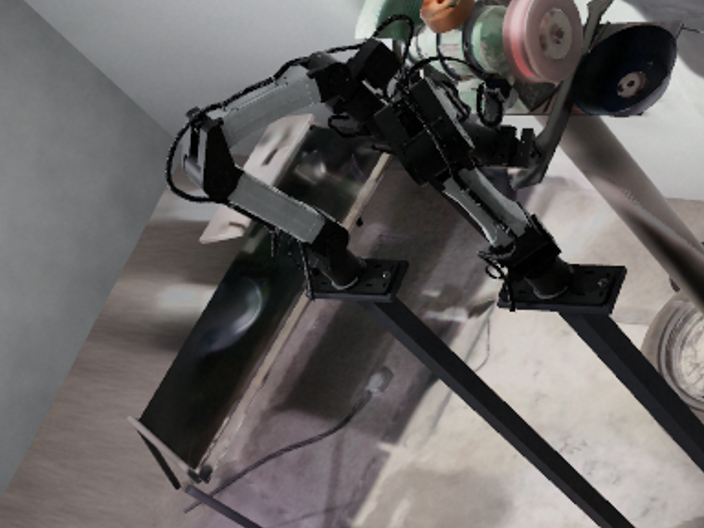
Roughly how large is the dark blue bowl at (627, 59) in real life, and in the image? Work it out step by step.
True size: about 19.1 cm
Edge pixels: (585, 113), (667, 31)
Size in the image = sqrt((667 - 585)^2 + (113 - 31)^2) = 116 px
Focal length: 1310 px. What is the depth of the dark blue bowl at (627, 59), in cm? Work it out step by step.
Distance from the camera = focal length * true size / size in the image = 1310 * 19.1 / 116 = 215.7 cm
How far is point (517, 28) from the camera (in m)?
2.157
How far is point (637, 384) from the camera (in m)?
2.229
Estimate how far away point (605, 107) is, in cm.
222.7
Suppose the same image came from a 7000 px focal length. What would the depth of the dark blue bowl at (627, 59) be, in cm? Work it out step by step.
Distance from the camera = focal length * true size / size in the image = 7000 * 19.1 / 116 = 1152.6 cm
